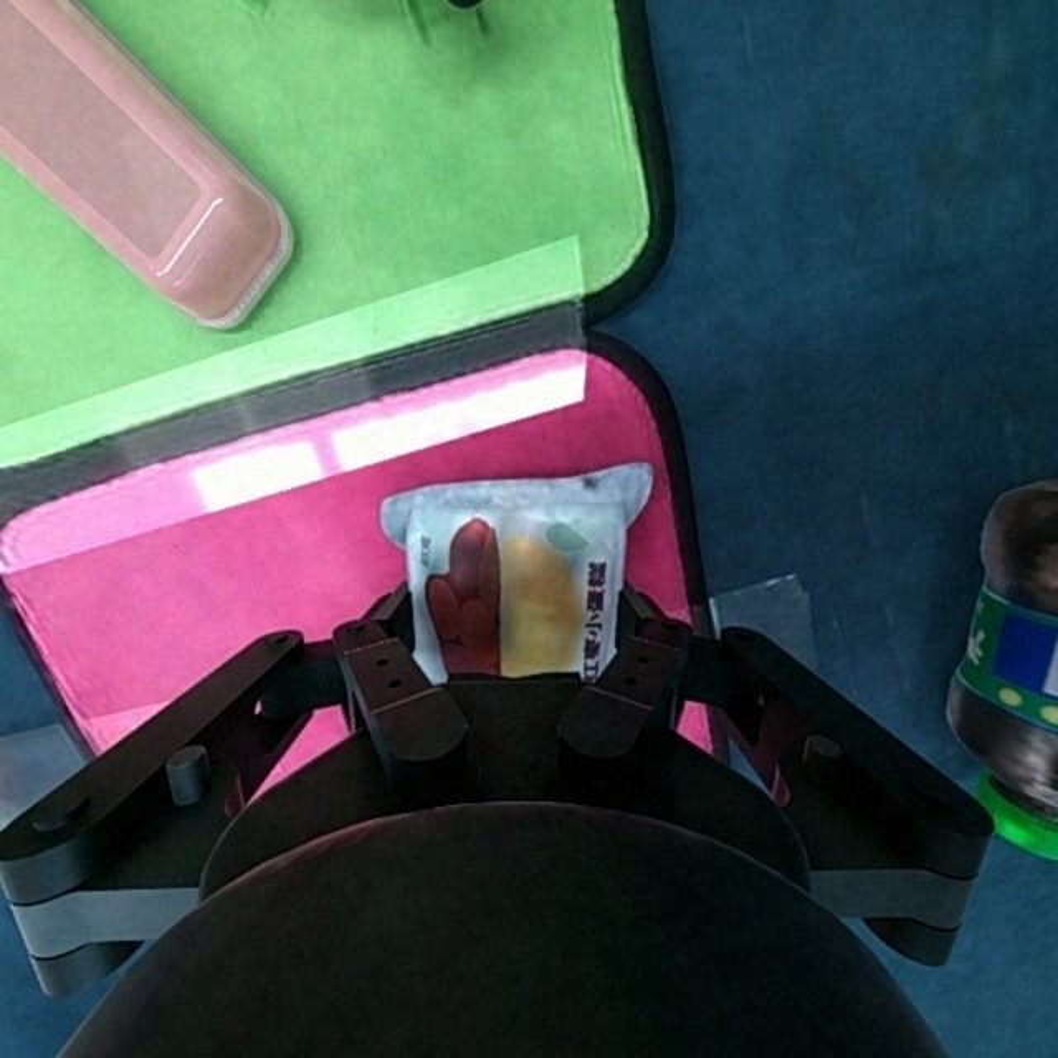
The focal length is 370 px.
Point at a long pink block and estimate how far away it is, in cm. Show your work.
Position in the image: (111, 124)
Edges: (62, 209), (168, 101)
Span in the image = √((168 - 62)² + (209 - 101)²) = 151 px
Physical span ≈ 4.5 cm
Depth = focal length × physical span / span in the image = 370 × 4.5 / 151 = 11.0 cm
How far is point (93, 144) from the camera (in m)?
0.10
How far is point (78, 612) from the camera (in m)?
0.16
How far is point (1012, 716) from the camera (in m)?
0.15
